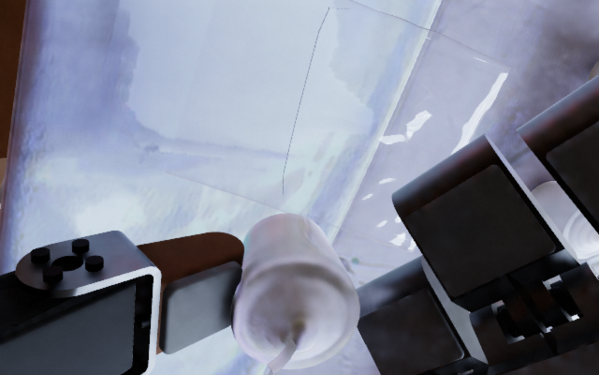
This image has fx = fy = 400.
From where the picture was taken, the white candle at (300, 285) is about 0.113 m away.
Of the two, the spot at pixel (422, 226) and the spot at pixel (158, 33), the farther is the spot at pixel (158, 33).
In the depth comparison of the spot at pixel (247, 272) and the spot at pixel (506, 215), the closer one is the spot at pixel (506, 215).
From the viewpoint of this photo, the spot at pixel (563, 309) is 0.098 m away.
The z-distance from the camera to the spot at pixel (586, 88) is 0.084 m.
The z-distance from the camera to the spot at pixel (455, 273) is 0.099 m.
The direct distance between the white candle at (300, 285) and the spot at pixel (247, 272) works out to 0.017 m.
The vector from the spot at pixel (422, 226) to the spot at pixel (506, 215) has a length of 0.020 m.
